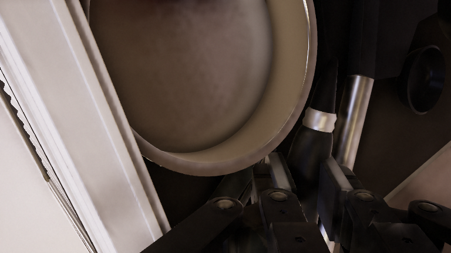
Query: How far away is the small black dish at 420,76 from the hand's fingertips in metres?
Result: 0.13 m
